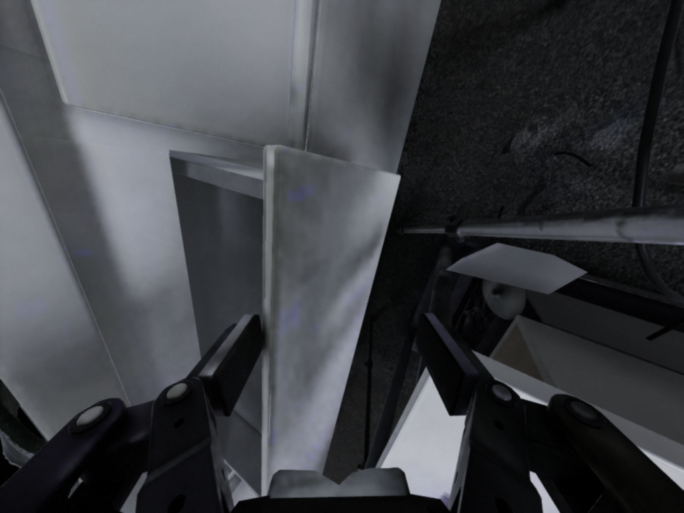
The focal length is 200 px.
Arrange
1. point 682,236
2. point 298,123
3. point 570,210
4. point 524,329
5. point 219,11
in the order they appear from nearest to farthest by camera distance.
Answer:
point 682,236
point 219,11
point 298,123
point 524,329
point 570,210

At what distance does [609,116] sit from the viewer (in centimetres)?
53.9

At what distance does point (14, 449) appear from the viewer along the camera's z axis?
7.33 inches

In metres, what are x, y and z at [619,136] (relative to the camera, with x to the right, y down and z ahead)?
(0.746, -0.322, 0.541)

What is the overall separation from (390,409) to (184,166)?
29.09 inches

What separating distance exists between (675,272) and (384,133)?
90.2cm

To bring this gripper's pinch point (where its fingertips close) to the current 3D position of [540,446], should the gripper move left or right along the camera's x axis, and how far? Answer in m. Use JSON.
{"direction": "right", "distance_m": 0.055}

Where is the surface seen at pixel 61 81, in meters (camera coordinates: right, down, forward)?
(-0.131, -0.082, 0.094)

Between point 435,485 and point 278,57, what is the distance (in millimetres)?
476

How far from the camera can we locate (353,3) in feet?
0.81

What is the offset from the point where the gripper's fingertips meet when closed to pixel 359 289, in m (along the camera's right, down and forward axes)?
(0.016, -0.004, 0.066)

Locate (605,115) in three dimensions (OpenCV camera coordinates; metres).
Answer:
(0.709, -0.378, 0.542)

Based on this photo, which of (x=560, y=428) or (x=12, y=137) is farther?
(x=12, y=137)

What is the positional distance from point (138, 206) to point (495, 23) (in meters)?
0.97

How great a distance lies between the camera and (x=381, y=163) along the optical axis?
20.77 inches

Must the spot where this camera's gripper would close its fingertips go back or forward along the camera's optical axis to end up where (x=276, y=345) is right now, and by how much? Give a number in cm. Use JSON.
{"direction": "back", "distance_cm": 3.2}

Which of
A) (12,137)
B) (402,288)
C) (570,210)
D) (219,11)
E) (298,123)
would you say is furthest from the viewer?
(402,288)

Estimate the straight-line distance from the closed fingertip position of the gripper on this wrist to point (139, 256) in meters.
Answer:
0.17

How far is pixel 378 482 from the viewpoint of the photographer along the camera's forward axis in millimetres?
45

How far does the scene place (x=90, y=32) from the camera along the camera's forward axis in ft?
0.32

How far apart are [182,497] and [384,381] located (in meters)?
1.34

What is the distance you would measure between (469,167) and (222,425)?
1.02 m

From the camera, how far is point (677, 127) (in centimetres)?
49.8

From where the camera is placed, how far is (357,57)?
0.29m

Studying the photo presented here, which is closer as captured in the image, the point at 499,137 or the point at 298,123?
the point at 298,123

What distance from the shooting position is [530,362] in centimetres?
30.8

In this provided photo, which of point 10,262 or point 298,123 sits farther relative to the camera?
point 298,123
